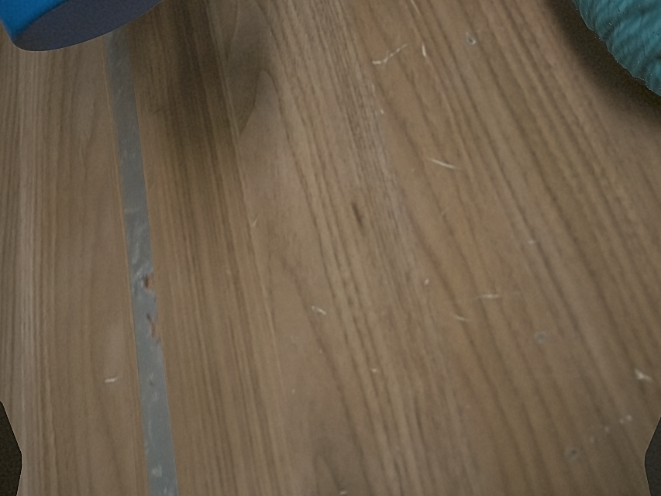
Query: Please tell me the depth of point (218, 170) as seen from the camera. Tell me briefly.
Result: About 431 mm from the camera.
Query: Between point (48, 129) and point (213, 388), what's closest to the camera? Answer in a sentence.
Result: Point (213, 388) is closer to the camera.
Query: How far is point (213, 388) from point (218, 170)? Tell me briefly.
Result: Estimated: 122 mm.
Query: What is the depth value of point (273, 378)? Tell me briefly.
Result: Roughly 366 mm from the viewpoint.
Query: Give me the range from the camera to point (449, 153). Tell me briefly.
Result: About 356 mm from the camera.
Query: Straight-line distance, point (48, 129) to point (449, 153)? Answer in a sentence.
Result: That's roughly 305 mm.
